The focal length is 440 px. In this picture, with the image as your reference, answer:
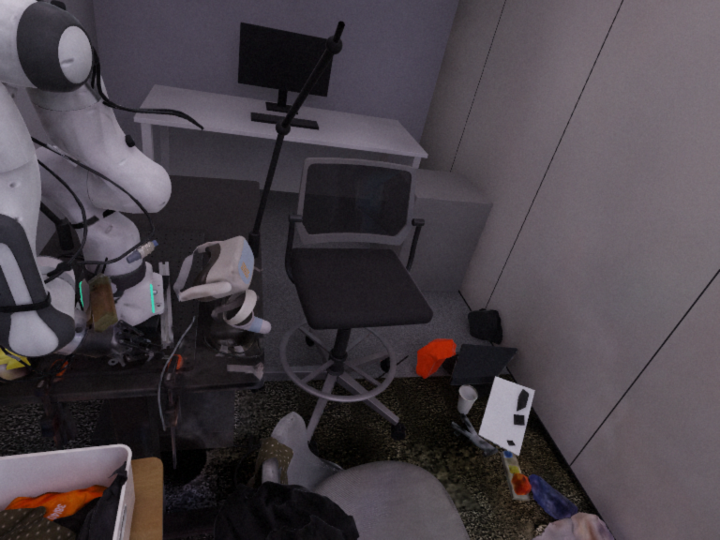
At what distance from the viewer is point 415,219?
5.734 ft

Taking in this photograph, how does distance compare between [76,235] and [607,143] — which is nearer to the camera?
[76,235]

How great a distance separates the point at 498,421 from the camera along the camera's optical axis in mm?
1974

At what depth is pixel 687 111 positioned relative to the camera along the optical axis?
1.544 metres

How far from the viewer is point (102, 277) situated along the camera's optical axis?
2.942 feet

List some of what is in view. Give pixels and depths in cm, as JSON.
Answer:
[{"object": "dotted cloth", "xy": [265, 453], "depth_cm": 87.1}, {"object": "white rectangular slab", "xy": [509, 395], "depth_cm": 201.7}, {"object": "white gadget", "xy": [220, 277], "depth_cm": 97.8}]

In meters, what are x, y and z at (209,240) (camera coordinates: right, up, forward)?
(-0.493, 0.097, 1.446)

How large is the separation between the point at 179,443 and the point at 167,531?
276mm

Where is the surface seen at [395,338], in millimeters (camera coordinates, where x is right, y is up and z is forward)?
(198, -388, 2488)

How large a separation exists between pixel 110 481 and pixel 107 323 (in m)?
0.317

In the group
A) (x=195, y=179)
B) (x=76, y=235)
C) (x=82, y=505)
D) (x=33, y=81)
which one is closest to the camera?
(x=33, y=81)

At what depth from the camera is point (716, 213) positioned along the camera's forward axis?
1438 mm

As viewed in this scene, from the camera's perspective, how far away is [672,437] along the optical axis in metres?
1.547

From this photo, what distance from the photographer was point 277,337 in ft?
7.595

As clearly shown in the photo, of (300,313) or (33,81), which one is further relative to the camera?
(300,313)

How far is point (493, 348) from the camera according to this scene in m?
2.343

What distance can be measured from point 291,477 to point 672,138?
170.6cm

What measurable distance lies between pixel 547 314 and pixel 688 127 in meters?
0.981
